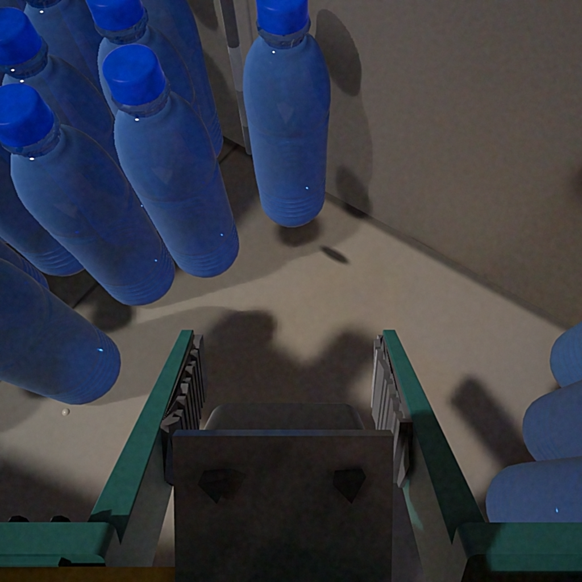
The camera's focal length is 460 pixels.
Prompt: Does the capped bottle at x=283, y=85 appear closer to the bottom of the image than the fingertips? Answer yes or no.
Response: no

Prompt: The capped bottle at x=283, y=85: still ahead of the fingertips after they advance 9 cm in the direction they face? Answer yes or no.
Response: yes

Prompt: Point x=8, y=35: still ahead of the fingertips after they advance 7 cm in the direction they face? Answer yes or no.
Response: yes

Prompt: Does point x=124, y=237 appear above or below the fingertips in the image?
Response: above

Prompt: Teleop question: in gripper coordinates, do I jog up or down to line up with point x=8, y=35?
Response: up

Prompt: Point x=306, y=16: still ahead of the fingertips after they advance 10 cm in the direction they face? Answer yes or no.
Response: yes

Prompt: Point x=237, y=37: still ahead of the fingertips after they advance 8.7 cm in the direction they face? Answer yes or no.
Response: yes

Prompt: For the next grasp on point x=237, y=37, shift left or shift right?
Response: left

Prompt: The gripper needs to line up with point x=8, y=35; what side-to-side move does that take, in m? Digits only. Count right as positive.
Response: -0.144

